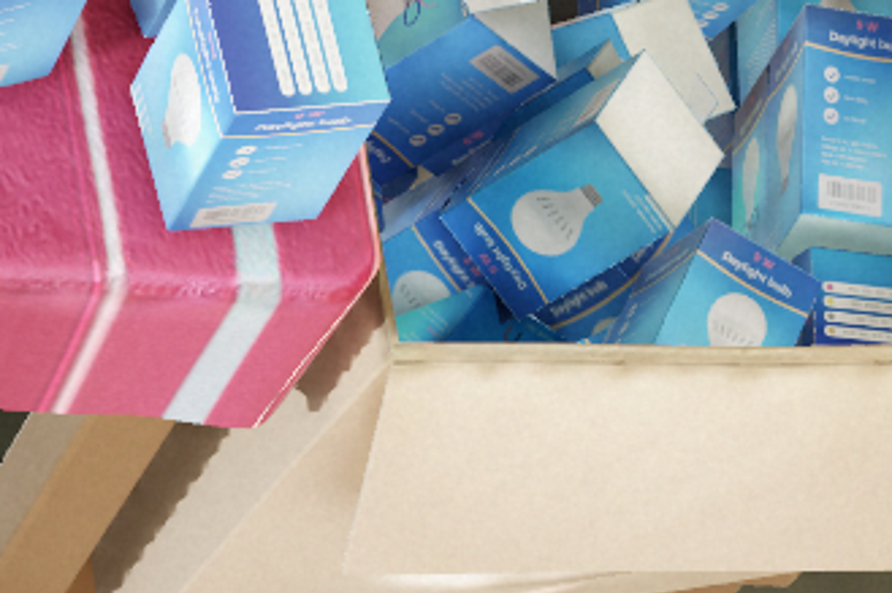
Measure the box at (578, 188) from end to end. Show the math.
Real span ≈ 13.0 cm
Edges: (470, 256), (695, 116)
Apparent span = sqrt((695 - 470)^2 + (256 - 116)^2) = 265 px
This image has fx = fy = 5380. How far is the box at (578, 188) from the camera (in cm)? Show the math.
Depth = focal length * real span / apparent span = 5380 * 13.0 / 265 = 263.9 cm
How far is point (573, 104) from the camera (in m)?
2.597
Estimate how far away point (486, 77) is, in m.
2.616
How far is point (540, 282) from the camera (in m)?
2.605
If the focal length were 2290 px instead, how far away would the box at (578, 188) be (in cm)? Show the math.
Depth = focal length * real span / apparent span = 2290 * 13.0 / 265 = 112.3 cm
